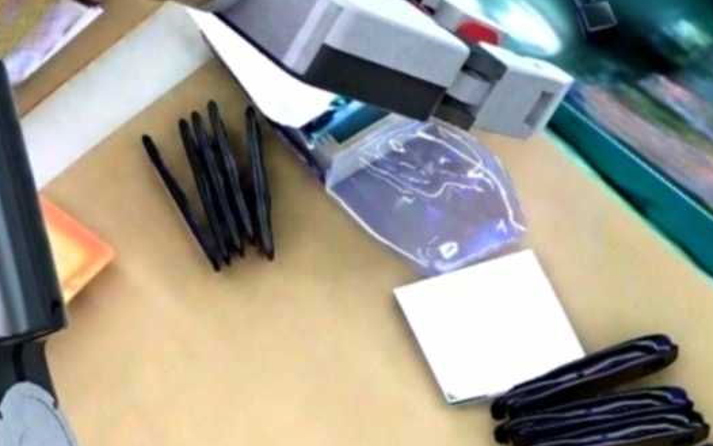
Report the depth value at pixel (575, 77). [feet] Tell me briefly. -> Roughly 4.3 feet from the viewpoint.
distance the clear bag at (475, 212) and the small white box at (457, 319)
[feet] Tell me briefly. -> About 0.2 feet.
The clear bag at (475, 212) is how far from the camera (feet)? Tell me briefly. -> I'd estimate 4.1 feet.
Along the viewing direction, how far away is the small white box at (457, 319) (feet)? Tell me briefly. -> 4.0 feet, roughly.
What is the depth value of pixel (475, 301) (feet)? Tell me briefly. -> 4.1 feet, roughly.
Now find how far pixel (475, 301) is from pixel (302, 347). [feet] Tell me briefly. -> Somewhere around 0.3 feet.
